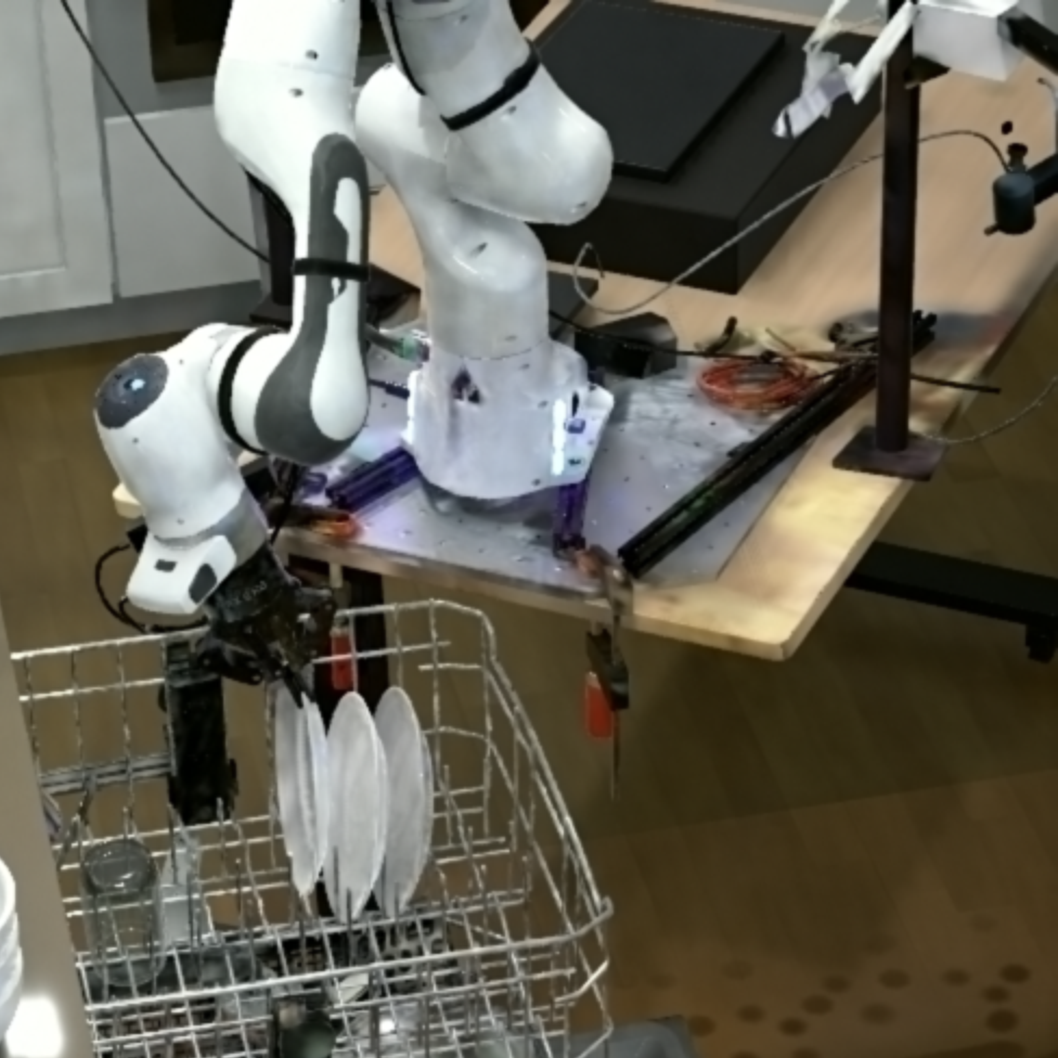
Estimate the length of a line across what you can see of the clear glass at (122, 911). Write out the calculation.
Real size ~ 6.8 cm
Edges: (82, 916), (164, 907)
Apparent size = sqrt((164 - 82)**2 + (916 - 907)**2) = 82 px
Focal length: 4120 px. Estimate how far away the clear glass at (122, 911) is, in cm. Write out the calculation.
Depth = focal length * real size / apparent size = 4120 * 6.8 / 82 = 341.7 cm
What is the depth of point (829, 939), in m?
4.480
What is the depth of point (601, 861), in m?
4.614
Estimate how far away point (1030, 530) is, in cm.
513.2
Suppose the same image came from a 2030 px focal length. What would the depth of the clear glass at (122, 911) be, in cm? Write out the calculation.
Depth = focal length * real size / apparent size = 2030 * 6.8 / 82 = 168.3 cm
